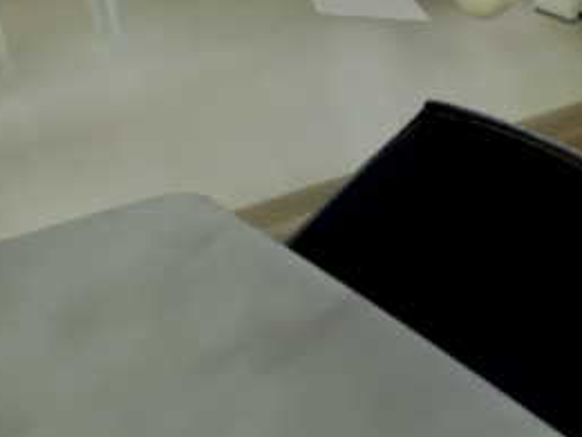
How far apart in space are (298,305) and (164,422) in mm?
141

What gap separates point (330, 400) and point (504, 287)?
0.582 feet

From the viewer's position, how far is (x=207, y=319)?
731 mm

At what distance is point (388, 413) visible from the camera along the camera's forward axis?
60.5cm

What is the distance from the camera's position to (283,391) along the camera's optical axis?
0.641 m

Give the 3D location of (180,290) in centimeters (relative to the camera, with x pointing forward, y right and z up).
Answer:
(77.5, -8.2, -5.3)

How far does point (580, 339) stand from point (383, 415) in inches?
5.60

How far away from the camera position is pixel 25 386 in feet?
2.270

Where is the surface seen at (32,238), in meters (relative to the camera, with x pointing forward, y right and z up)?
(0.895, -0.220, -0.018)

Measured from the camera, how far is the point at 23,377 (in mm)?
702

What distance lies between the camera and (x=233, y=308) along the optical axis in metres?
0.739

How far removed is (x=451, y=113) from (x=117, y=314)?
280 millimetres

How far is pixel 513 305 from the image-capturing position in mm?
732

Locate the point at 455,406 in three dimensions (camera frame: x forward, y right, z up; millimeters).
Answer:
(600, 95, -109)

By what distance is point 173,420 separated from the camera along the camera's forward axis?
0.632 metres

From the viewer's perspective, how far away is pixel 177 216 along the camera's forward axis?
889 millimetres

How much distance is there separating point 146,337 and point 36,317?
0.101 meters
